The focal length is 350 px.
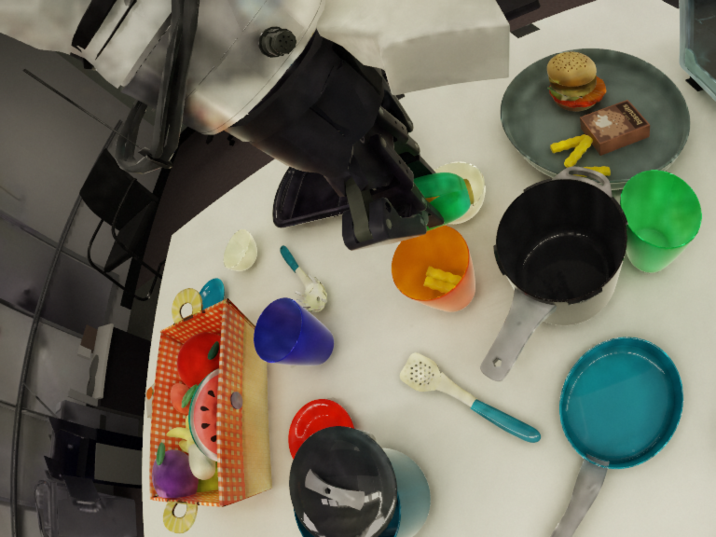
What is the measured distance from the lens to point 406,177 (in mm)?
205

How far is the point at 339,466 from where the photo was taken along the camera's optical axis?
265 mm

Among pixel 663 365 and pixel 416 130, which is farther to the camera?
pixel 416 130

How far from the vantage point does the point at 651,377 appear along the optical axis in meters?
0.23

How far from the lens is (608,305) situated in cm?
28.1

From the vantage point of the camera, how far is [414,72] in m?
0.09

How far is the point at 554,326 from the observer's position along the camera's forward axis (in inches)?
12.02

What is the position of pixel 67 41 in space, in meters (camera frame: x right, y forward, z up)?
(-0.101, 0.076, 0.079)

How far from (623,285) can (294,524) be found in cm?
45.7

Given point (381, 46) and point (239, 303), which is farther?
point (239, 303)

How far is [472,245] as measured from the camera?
0.39 m

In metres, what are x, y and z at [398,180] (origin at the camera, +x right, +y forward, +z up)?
(0.024, 0.207, 0.053)

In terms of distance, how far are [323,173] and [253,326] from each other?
1.178 ft

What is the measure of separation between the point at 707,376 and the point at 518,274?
0.23 m

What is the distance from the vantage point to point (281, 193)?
0.60 metres

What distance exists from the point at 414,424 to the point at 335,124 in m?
0.30

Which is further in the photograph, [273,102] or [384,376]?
[384,376]

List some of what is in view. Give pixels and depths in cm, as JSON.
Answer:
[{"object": "slotted utensil", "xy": [452, 390], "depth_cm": 32.8}, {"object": "pot", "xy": [543, 252], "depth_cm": 34.0}, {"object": "green cup", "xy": [657, 205], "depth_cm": 25.1}, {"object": "blue cup", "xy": [281, 319], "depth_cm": 43.5}, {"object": "toy burger", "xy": [575, 87], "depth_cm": 34.3}, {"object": "teal frying pan", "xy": [641, 397], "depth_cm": 22.8}]
